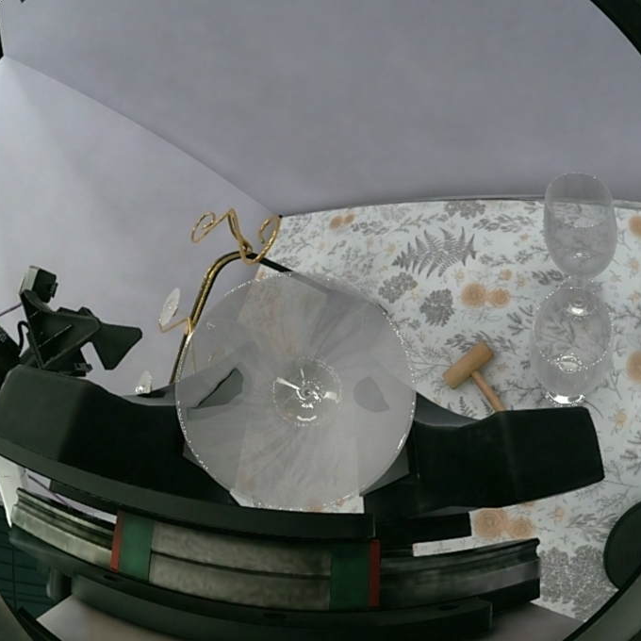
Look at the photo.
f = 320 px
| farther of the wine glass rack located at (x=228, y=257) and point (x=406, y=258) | point (x=406, y=258) |
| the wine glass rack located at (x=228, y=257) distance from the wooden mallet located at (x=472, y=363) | 33.6 centimetres |
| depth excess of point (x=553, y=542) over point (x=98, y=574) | 21.1 centimetres |
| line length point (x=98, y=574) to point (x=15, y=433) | 2.3 centimetres |
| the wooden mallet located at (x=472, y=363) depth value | 37.3 centimetres |
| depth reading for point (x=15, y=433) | 2.8 centimetres |
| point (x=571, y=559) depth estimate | 20.8 centimetres |
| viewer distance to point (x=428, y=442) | 6.0 centimetres |
